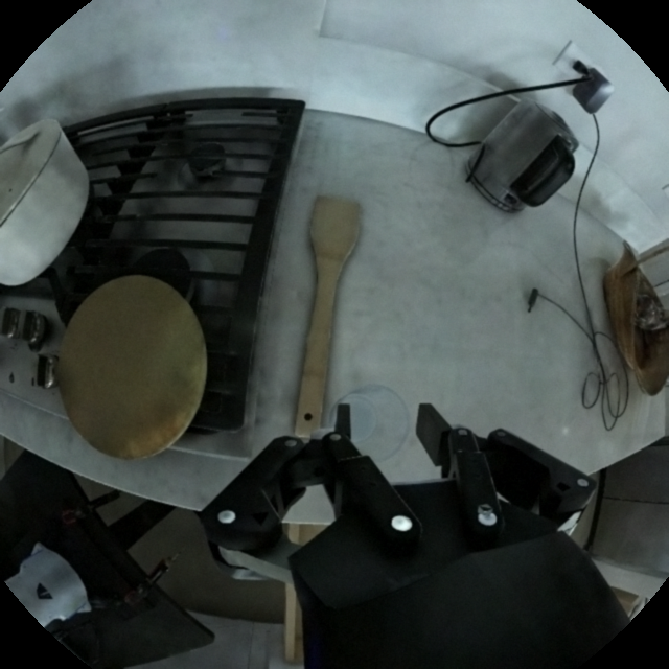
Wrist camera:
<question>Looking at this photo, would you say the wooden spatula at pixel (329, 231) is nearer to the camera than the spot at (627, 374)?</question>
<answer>yes</answer>
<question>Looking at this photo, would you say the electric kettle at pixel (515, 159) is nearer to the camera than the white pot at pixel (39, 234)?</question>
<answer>no</answer>
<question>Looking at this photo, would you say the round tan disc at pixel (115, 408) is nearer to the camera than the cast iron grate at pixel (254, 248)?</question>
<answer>yes</answer>
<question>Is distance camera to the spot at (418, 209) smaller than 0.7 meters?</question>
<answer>yes</answer>
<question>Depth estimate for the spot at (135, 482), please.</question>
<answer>~23.3 centimeters</answer>
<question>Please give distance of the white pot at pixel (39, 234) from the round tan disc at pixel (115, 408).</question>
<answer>~21.2 centimeters</answer>
